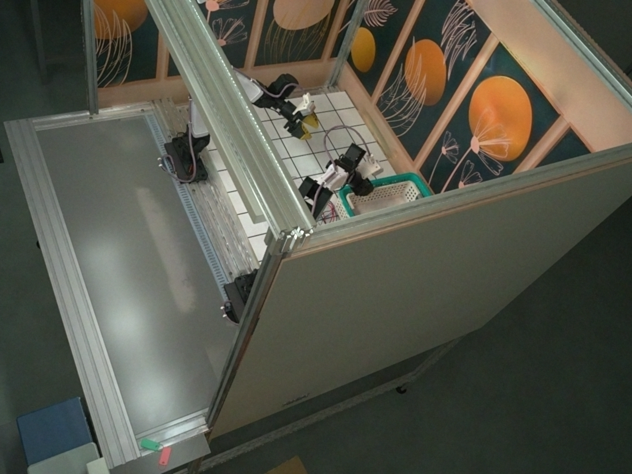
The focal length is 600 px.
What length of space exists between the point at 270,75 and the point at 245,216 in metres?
0.701

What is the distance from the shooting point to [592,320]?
10.757 ft

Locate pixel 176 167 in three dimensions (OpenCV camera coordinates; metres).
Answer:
(-0.494, -0.246, 2.113)

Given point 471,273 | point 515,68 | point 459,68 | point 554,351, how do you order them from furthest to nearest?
1. point 554,351
2. point 459,68
3. point 515,68
4. point 471,273

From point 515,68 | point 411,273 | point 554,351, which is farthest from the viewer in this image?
point 554,351

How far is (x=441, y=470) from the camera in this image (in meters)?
2.586

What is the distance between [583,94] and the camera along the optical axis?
62.84 inches

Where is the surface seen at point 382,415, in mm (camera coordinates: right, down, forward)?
(298, 795, 2656)

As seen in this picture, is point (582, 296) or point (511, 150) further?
point (582, 296)

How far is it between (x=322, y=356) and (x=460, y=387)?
1.550 metres

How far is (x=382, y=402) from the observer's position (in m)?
2.691

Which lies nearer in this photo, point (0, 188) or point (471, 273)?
point (471, 273)

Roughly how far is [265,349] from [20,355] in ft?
5.227

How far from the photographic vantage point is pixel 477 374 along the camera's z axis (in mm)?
2901

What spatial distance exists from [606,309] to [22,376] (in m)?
2.961

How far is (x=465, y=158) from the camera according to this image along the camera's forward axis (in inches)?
80.75

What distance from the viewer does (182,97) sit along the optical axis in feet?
7.679

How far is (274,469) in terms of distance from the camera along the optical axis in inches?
65.30

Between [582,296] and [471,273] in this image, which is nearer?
[471,273]

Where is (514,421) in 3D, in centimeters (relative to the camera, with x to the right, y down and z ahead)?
(93.7, 86.9, 281.2)

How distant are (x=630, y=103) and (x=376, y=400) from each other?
1.702 meters

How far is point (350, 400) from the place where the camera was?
2446 mm

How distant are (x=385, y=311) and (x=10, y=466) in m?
1.039
